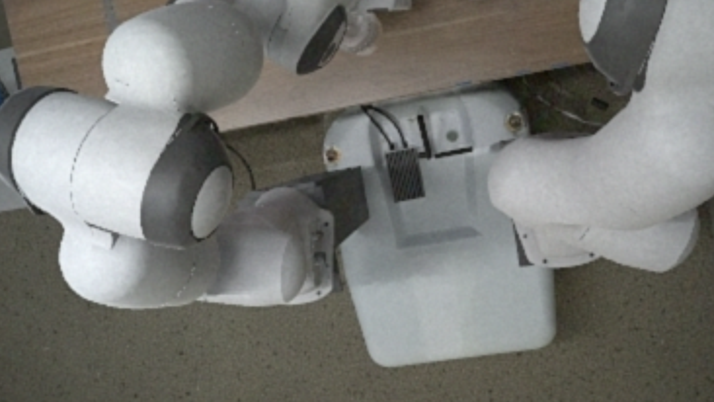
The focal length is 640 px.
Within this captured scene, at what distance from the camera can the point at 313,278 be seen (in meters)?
1.143

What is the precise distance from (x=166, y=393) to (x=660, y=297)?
1.678 meters

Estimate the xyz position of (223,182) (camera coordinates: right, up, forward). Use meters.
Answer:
(-0.115, 0.016, 0.550)

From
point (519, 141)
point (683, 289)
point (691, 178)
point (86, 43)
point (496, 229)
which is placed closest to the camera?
point (691, 178)

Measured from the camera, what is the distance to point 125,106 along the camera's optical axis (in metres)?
0.554

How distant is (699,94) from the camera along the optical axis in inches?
19.26

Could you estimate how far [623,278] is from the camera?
6.339 ft

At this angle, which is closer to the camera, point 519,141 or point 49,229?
point 519,141

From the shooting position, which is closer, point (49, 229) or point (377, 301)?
point (377, 301)

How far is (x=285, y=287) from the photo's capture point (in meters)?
0.828

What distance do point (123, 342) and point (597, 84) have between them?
180.0 centimetres

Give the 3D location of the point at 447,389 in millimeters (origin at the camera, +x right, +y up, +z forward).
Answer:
(297, -616, 2073)

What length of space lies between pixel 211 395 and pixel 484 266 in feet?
3.767

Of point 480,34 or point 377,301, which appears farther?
point 377,301

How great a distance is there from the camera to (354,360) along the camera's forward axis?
2120mm

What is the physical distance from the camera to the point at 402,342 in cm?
169.5

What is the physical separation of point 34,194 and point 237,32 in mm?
240

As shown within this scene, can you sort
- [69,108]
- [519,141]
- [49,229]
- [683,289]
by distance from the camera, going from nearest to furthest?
[69,108]
[519,141]
[683,289]
[49,229]

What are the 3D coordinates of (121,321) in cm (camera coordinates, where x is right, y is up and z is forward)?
(-83.0, -42.5, 226.0)

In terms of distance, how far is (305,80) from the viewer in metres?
1.171

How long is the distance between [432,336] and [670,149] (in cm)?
124.9

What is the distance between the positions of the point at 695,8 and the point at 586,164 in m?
0.205

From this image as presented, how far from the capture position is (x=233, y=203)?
84.01 inches
